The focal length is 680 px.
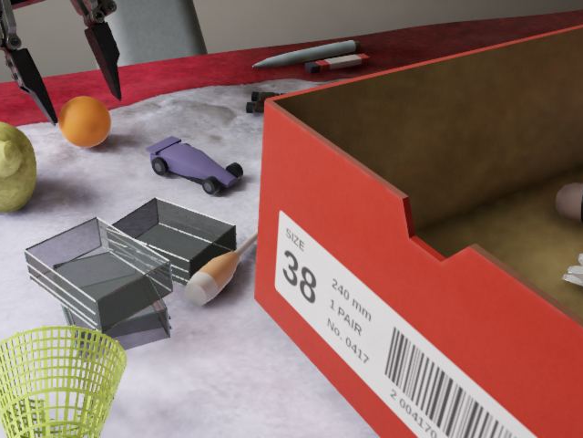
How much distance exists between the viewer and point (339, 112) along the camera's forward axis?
314mm

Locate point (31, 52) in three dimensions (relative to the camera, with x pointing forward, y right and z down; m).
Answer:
(1.883, -0.730, -0.466)

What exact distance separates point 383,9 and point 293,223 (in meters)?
2.034

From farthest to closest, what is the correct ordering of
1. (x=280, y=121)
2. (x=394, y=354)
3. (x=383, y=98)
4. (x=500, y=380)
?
1. (x=383, y=98)
2. (x=280, y=121)
3. (x=394, y=354)
4. (x=500, y=380)

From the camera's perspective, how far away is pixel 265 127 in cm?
29.3

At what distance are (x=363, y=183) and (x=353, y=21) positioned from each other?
6.671ft

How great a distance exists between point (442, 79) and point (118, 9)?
2.592 ft

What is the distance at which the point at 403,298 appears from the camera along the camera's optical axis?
0.802ft

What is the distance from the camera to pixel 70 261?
36.9 cm

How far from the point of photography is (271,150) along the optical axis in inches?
11.58

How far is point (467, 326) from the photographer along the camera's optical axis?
0.220 meters

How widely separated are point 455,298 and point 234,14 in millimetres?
1930

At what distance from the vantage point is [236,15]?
6.663 feet

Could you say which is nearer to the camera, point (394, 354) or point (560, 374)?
point (560, 374)

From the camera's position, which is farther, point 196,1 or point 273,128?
point 196,1

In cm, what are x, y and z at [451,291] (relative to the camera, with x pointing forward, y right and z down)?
(22.2, 5.2, 2.4)

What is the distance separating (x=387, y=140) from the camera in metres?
0.345
